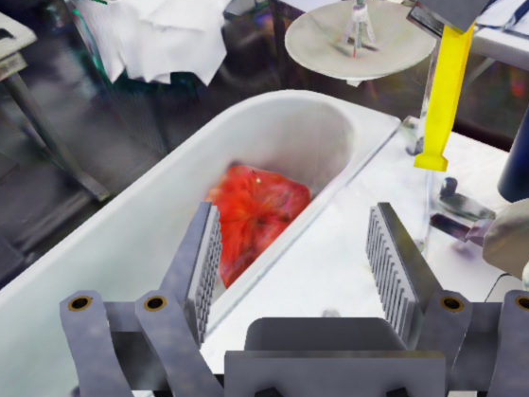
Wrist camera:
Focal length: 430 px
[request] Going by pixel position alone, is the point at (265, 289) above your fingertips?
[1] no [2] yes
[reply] 1
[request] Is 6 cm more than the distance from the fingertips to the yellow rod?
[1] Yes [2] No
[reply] 2
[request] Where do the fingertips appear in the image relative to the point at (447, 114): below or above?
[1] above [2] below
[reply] 2
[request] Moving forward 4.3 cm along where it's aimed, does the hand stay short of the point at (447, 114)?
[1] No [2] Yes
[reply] 1
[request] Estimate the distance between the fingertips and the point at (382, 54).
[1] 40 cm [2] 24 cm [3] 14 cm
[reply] 2
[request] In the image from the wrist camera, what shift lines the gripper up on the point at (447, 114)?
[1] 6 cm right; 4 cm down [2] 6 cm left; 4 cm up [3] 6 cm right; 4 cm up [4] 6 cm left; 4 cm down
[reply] 3
